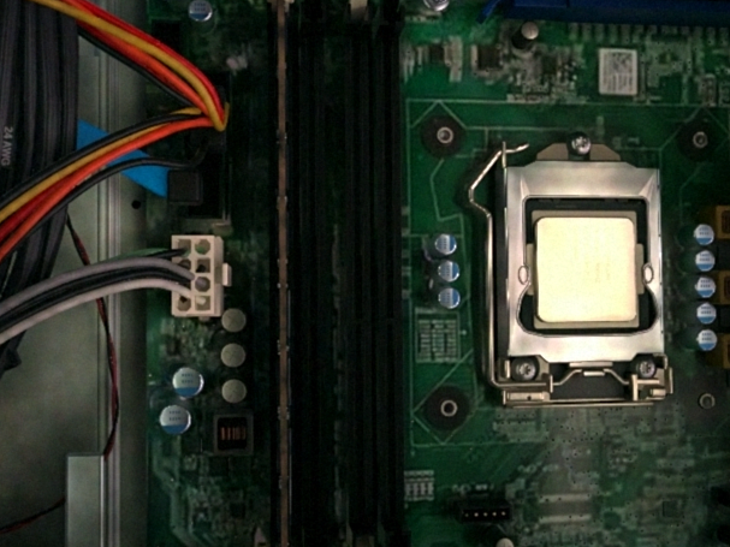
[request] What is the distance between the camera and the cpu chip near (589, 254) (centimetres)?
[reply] 20.2 centimeters
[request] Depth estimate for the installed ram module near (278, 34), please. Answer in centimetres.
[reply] 16.9 centimeters
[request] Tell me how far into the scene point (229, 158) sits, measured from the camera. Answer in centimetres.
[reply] 19.9 centimeters
